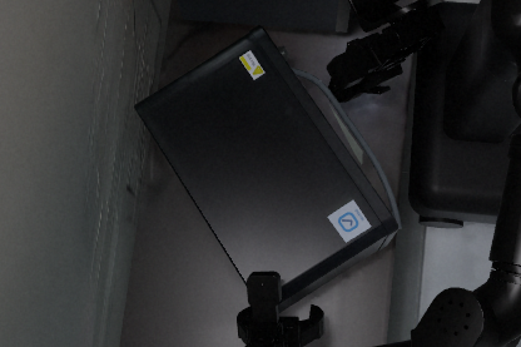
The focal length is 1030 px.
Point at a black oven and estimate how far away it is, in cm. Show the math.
Position in the image: (226, 115)
Edge pixels: (207, 57), (343, 272)
Apparent size = √((343 − 207)² + (272 − 57)²) = 254 px
Actual size ≈ 42.6 cm
Distance from the camera = focal length × actual size ÷ apparent size = 1030 × 42.6 ÷ 254 = 172.7 cm
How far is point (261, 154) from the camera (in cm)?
172.6
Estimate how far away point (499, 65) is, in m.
1.435
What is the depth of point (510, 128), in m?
2.073
